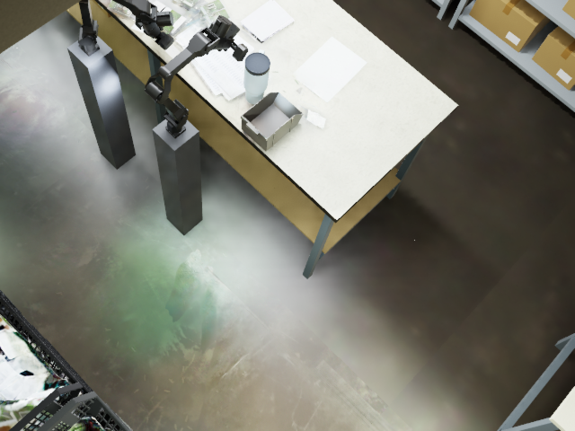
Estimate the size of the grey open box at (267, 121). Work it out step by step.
True size ≈ 23.5 cm
Opposite edges: (251, 138), (288, 101)
Apparent size = √((288 − 251)² + (138 − 101)²) = 52 px
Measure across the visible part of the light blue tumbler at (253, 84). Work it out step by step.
True size ≈ 9.7 cm
Opposite edges: (243, 83), (266, 86)
Apparent size = √((266 − 243)² + (86 − 83)²) = 23 px
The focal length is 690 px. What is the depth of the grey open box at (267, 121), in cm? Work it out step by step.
Depth = focal length × true size / apparent size = 690 × 23.5 / 52 = 311.8 cm
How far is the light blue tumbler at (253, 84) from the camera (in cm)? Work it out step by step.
Depth = focal length × true size / apparent size = 690 × 9.7 / 23 = 291.0 cm
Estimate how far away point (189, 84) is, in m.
3.04
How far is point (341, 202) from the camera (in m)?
2.88
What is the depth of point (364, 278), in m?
3.81
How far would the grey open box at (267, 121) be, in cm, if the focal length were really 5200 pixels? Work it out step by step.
Depth = focal length × true size / apparent size = 5200 × 23.5 / 52 = 2350.0 cm
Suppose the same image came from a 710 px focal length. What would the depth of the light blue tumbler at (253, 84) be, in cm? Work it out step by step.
Depth = focal length × true size / apparent size = 710 × 9.7 / 23 = 299.4 cm
